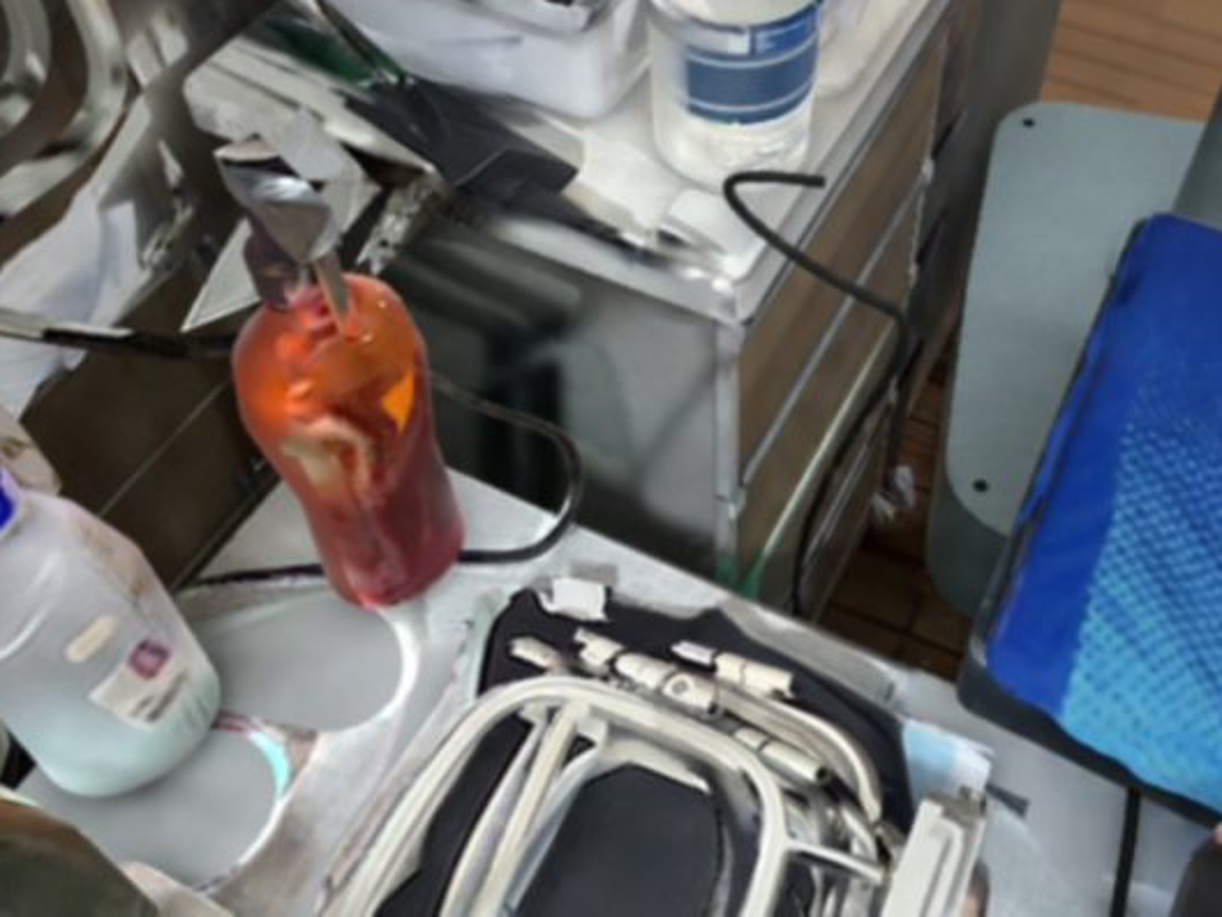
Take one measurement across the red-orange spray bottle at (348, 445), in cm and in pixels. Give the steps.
Physical size ~ 6.9 cm
Edges: (276, 468), (434, 419)
Apparent size = sqrt((434 - 276)**2 + (468 - 419)**2) = 165 px
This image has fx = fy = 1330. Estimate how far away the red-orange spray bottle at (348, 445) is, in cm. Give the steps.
Distance from the camera = focal length * physical size / apparent size = 1330 * 6.9 / 165 = 55.6 cm
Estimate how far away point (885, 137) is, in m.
0.924
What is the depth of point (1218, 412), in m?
0.620
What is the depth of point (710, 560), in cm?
93.4
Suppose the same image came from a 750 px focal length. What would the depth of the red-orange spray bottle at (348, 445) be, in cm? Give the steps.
Distance from the camera = focal length * physical size / apparent size = 750 * 6.9 / 165 = 31.4 cm
